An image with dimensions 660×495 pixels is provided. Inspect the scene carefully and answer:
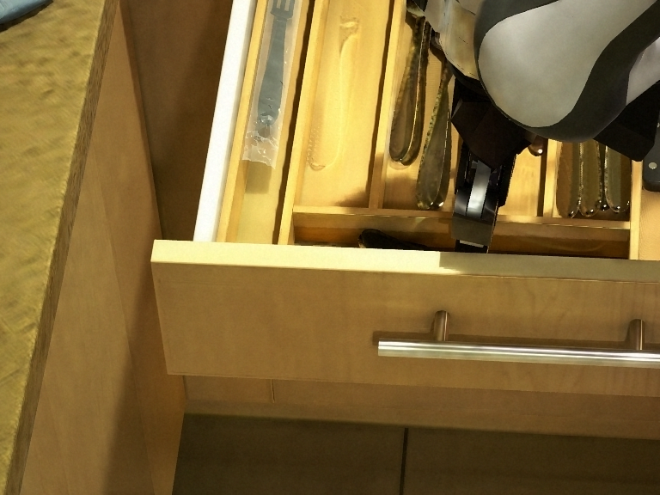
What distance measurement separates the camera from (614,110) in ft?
4.682

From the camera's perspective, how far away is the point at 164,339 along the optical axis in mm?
1732

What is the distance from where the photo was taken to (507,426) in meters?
2.558

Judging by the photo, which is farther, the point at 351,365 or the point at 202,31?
the point at 202,31

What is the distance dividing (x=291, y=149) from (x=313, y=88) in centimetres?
4.6

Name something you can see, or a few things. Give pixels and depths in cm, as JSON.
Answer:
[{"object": "knives", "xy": [573, 181], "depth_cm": 180.3}, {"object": "plastic wrapped utensil", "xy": [265, 118], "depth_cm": 183.4}, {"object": "open drawer", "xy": [312, 324], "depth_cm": 170.5}, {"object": "table knife", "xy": [587, 200], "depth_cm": 179.4}]

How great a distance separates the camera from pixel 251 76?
6.059 feet

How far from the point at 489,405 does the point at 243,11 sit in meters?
0.684

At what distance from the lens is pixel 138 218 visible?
2.149 meters

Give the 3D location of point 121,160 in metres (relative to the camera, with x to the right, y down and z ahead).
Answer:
(-0.167, -0.070, 2.054)

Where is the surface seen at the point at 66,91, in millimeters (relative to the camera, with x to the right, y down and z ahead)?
(-175, -104, 1707)

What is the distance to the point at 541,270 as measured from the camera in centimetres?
165.2

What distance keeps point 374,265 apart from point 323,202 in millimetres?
158

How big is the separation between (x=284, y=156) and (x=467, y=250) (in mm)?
198

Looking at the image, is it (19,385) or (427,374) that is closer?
(19,385)

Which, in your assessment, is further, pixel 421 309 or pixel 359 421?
pixel 359 421

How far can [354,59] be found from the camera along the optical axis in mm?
1896

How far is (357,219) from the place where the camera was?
1.763m
